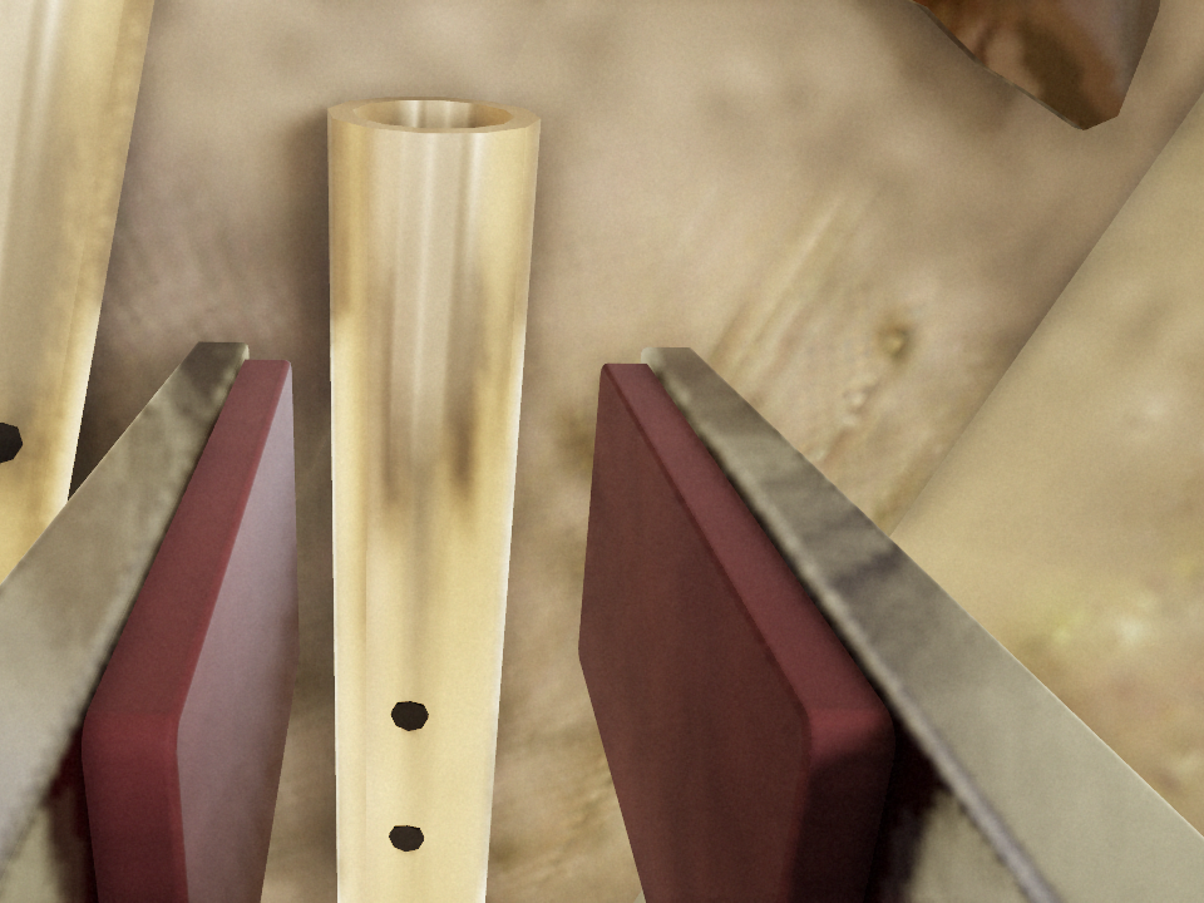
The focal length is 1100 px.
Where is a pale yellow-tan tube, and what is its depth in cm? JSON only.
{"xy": [420, 439], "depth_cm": 8.1}
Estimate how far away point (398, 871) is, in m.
0.101
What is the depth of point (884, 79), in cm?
9.3
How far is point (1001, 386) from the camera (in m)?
0.110
